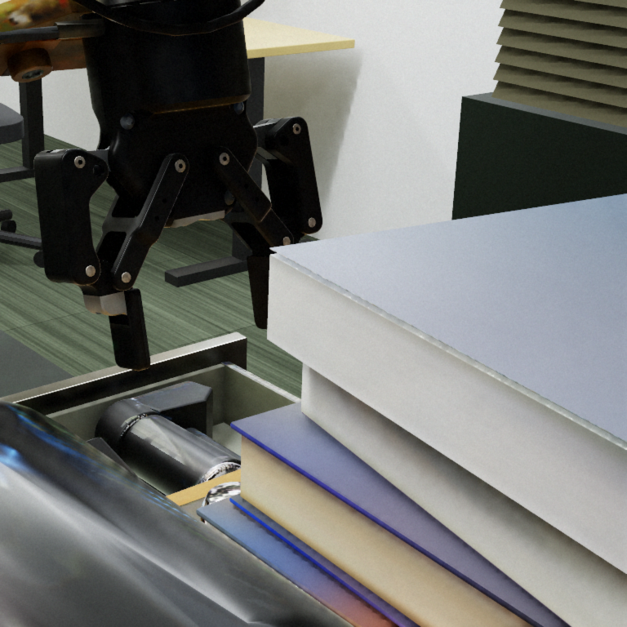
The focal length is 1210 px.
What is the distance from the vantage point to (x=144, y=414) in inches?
40.88

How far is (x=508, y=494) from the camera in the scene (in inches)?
11.99

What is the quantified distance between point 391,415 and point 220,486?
288mm

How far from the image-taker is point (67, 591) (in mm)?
232

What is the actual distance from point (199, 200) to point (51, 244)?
0.07m

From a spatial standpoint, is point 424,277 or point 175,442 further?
point 175,442

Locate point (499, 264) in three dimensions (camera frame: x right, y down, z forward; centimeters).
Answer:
(5.8, -1.5, 37.8)

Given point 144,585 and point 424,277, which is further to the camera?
point 424,277

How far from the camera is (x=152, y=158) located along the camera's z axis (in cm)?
55.3

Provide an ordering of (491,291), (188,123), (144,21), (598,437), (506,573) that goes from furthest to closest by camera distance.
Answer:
(188,123) → (144,21) → (491,291) → (506,573) → (598,437)

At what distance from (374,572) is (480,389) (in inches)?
3.46

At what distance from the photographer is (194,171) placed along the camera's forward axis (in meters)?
0.57

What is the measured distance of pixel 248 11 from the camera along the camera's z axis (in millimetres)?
541

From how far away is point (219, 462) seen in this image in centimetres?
96.6

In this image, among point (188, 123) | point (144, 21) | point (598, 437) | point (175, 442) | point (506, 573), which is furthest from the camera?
point (175, 442)

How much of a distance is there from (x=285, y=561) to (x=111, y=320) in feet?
0.69

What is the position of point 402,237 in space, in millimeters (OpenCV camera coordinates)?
(29, -25, 400)

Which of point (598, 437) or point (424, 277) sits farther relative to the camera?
point (424, 277)

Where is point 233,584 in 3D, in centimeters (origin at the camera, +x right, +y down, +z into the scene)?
(-1.5, 5.2, 23.4)

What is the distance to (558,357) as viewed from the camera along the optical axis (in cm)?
31.0

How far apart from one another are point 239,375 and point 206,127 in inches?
22.45

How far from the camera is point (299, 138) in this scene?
606 millimetres

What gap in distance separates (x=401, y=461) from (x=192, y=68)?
0.24 m
